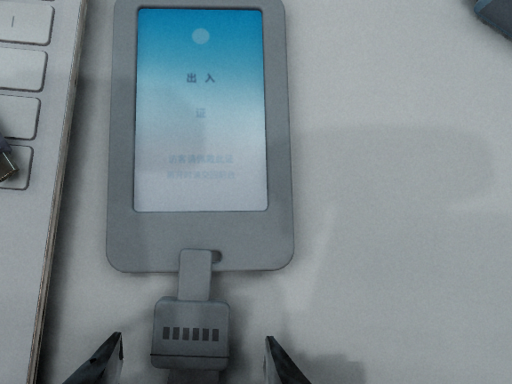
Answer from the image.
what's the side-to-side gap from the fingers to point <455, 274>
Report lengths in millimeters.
101 millimeters right
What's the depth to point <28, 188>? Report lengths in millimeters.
approx. 115 millimeters
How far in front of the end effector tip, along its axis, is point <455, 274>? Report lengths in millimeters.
approx. 26 millimeters
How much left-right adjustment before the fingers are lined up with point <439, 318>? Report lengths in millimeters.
93 millimeters right
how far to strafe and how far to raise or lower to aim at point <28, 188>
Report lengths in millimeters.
59 millimeters left, 46 millimeters up
